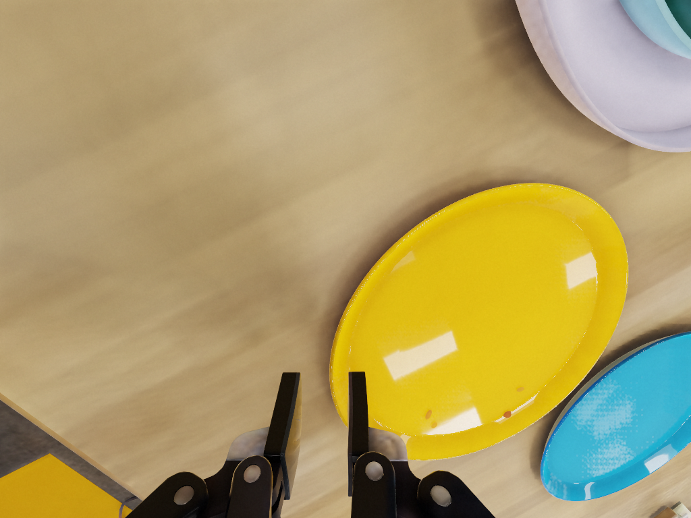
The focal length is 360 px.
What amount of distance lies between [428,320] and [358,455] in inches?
3.54

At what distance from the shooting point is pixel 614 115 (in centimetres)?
15.8

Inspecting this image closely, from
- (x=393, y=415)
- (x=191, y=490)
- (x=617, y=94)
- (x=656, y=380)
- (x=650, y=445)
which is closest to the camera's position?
(x=191, y=490)

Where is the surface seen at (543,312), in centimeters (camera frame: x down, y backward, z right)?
(3.1, -20.6, 11.4)

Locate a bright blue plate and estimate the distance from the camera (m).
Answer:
(612, 442), 0.297 m

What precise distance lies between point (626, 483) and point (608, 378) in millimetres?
150

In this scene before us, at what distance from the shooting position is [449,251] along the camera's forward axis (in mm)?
171

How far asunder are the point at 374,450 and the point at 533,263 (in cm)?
13.1

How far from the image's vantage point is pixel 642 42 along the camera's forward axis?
14.7cm

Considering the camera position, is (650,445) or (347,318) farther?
(650,445)

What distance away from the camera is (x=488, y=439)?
0.775 feet

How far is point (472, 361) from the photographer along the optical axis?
208mm

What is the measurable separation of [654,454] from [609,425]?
0.093 m

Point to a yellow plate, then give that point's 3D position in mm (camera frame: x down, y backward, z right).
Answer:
(493, 326), at (38, -200, 83)

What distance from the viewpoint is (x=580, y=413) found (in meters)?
0.265

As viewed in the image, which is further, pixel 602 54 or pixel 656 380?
pixel 656 380

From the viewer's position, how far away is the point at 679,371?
277mm

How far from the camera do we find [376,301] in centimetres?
17.2

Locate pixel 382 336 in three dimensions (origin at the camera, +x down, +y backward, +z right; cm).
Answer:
(3.9, -18.2, 1.9)
